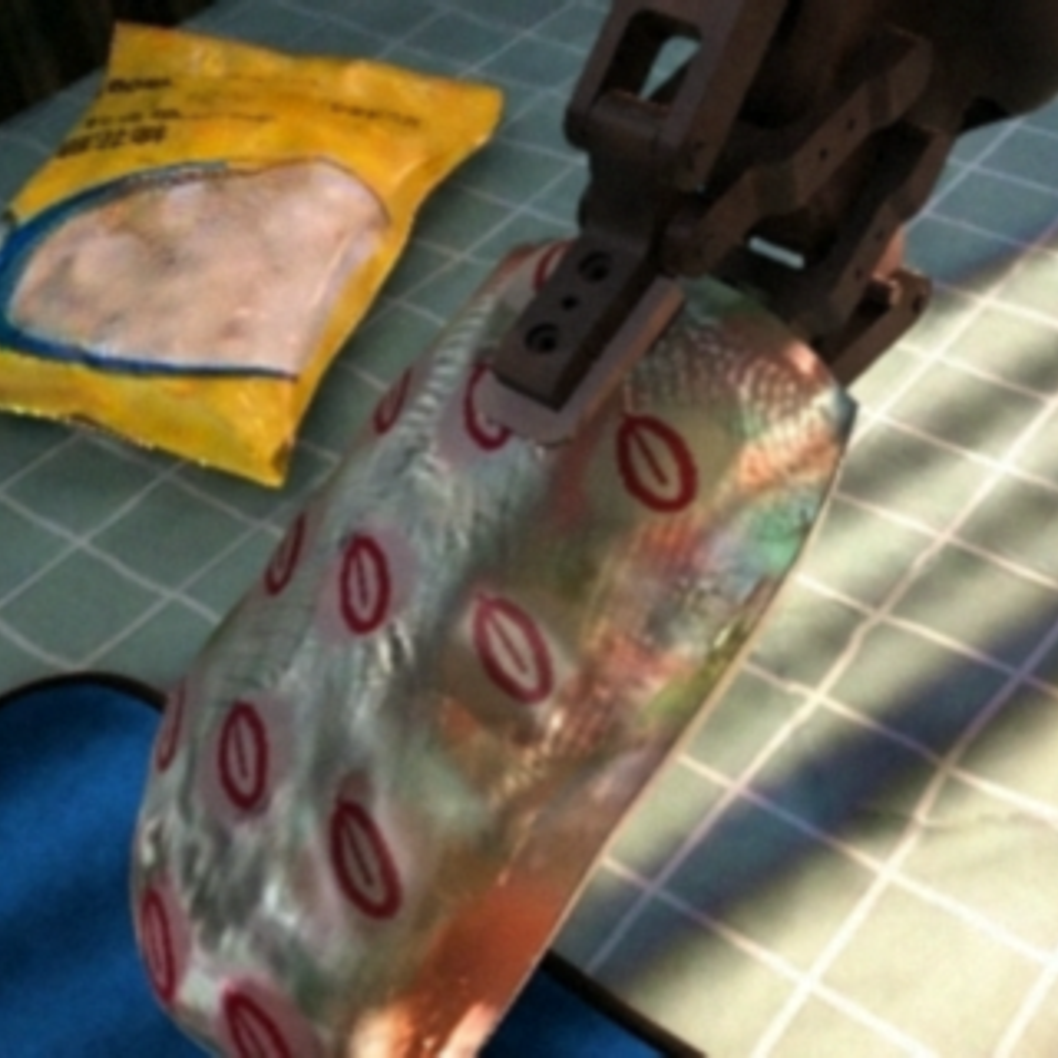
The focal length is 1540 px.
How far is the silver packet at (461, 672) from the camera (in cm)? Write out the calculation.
Real span ≈ 15.7 cm
Edge pixels: (205, 1048), (726, 284)
Apparent span = √((726 − 205)² + (1048 − 284)²) = 925 px
Depth = focal length × real span ÷ apparent span = 1540 × 15.7 ÷ 925 = 26.1 cm
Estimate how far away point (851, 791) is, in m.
0.42
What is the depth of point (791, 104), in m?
0.28
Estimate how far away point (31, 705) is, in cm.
45.0
